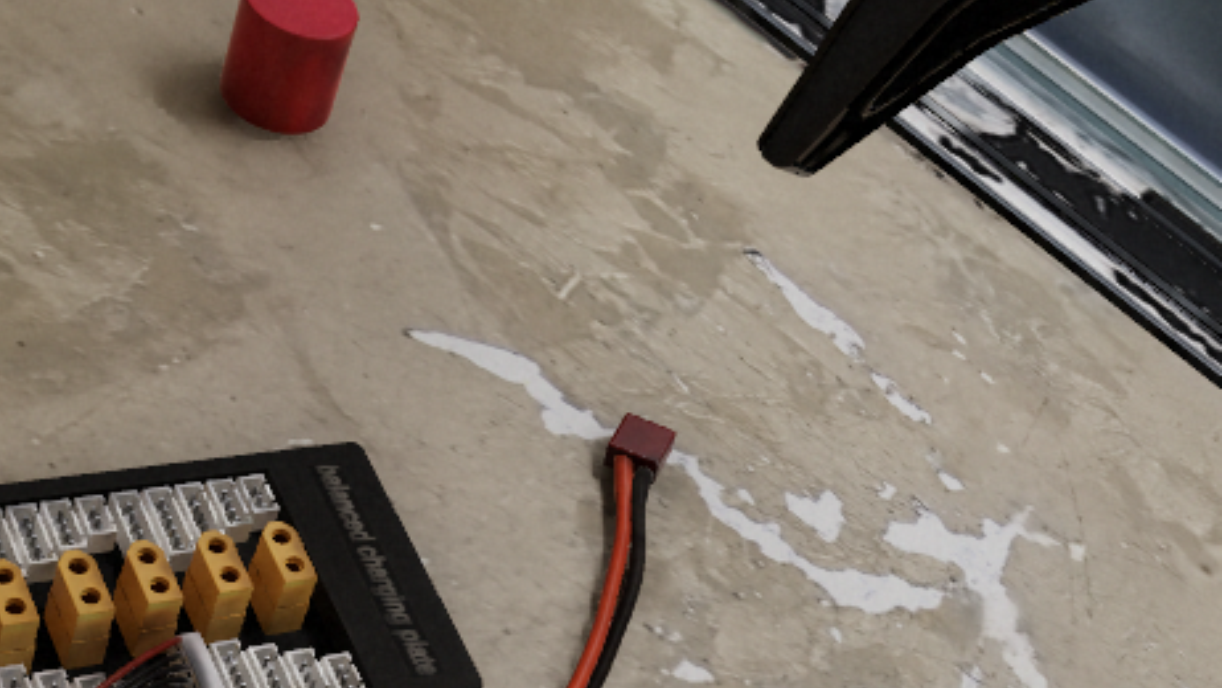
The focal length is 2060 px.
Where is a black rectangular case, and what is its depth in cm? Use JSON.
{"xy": [271, 625], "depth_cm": 40.5}
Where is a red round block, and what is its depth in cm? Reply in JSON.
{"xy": [273, 54], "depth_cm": 50.6}
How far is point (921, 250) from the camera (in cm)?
58.5
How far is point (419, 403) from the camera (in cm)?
47.9
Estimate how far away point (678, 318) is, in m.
0.529
